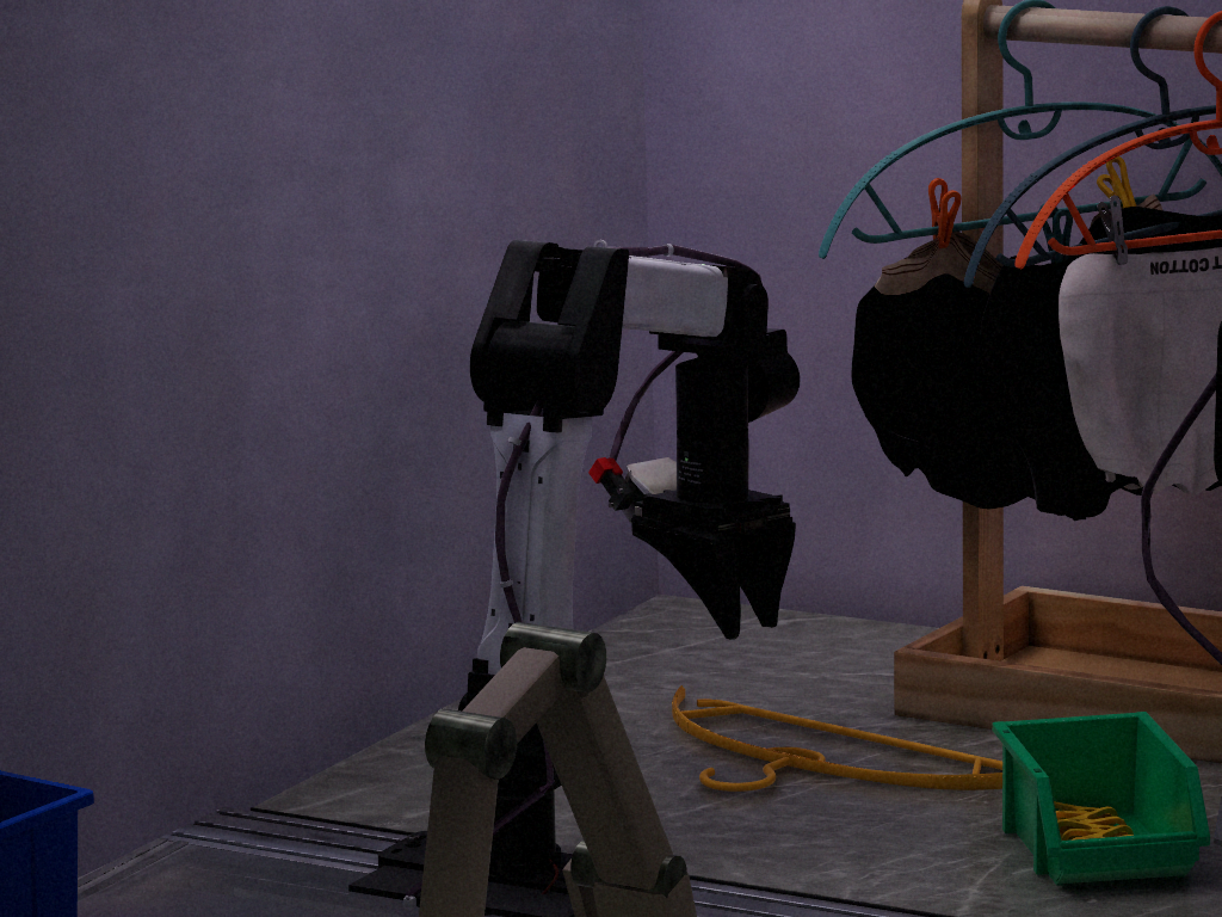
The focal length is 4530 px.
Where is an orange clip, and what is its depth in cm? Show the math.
Position in the image: (946, 229)
Endpoints: (943, 179), (949, 239)
Size in pixels = √((949 - 943)² + (239 - 179)²) = 60 px
Actual size ≈ 5.0 cm
Depth = focal length · actual size / size in pixels = 4530 · 5.0 / 60 = 377.5 cm
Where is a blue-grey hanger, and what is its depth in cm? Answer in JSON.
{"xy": [1020, 189], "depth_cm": 360.4}
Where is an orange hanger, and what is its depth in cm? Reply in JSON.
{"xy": [1193, 135], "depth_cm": 359.7}
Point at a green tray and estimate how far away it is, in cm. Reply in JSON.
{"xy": [1164, 837], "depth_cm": 329.7}
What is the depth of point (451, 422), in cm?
380.3
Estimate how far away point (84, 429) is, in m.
3.342
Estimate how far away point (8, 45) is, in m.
3.227
